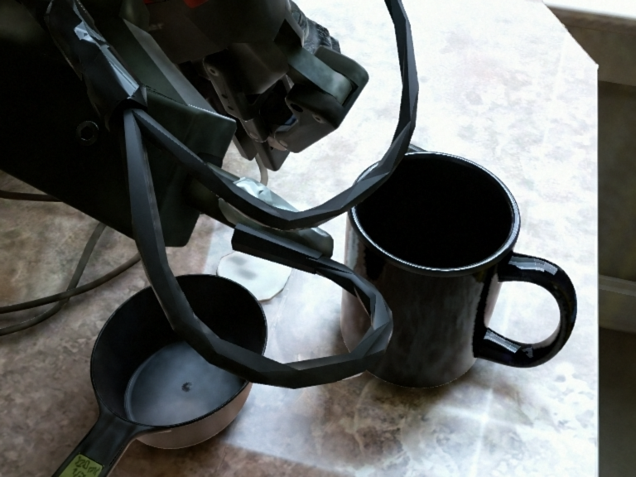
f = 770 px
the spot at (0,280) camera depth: 17.8 inches
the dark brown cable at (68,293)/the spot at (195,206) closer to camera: The spot at (195,206)
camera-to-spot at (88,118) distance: 7.8 inches
